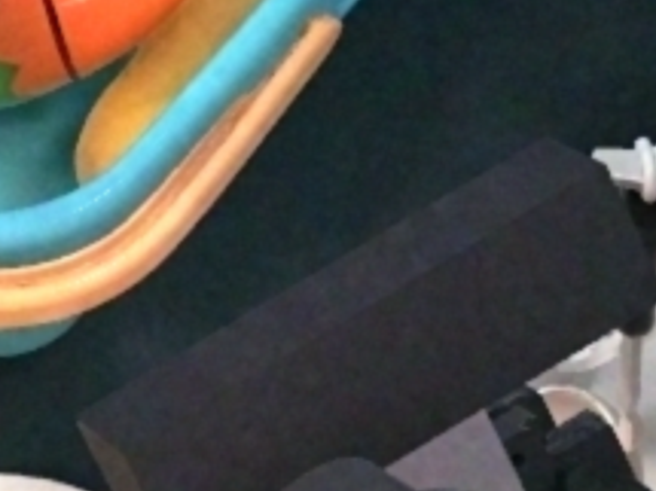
Does pixel (239,446) appear closer to the camera than the teal basket at (35,260) in this picture? Write 1 for yes and 0 for no.
Answer: 1
How much distance lies between pixel (425,422) and pixel (187,300), point to point in feet?
Answer: 1.2
What's the camera's distance to pixel (263,147) in feet?
Answer: 4.3
how far is pixel (239,446) from the teal basket at (35,260) in real life
I need it in feet.
Answer: 0.8
Give me the depth of pixel (187,300). I need it in feet.
Answer: 4.2
I'd like the distance from the camera to pixel (62,422). I need it in feet.
Answer: 4.2
Estimate how far from the lens pixel (297,272) is. I need it in feet.
Answer: 4.2
depth from camera for pixel (565,364)
I need it in feet.
Answer: 4.0
